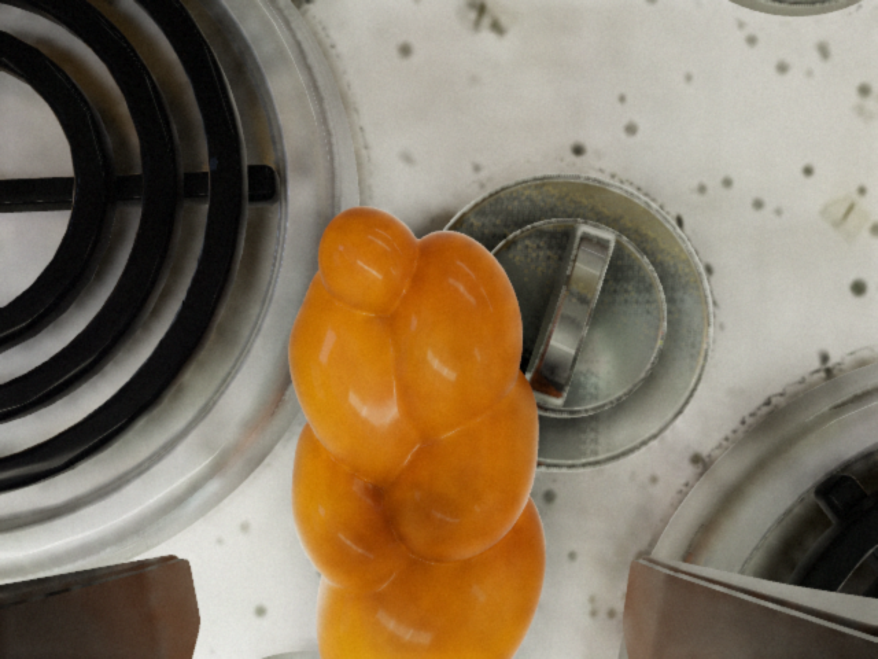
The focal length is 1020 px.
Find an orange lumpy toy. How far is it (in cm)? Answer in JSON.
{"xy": [383, 481], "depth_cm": 15.5}
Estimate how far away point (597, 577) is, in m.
0.179
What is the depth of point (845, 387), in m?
0.174
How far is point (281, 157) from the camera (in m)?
0.175
